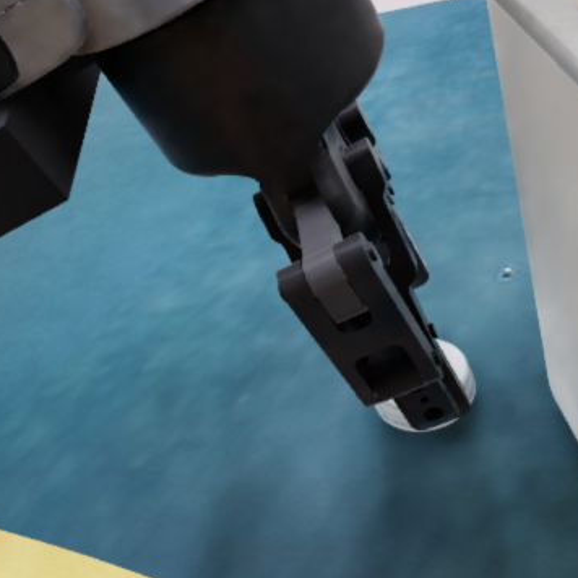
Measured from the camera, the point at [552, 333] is 0.266m away.
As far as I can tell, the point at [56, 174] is 0.213m from the camera.
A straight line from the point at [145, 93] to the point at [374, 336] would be 0.089m long.
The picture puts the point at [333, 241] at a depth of 0.213m.
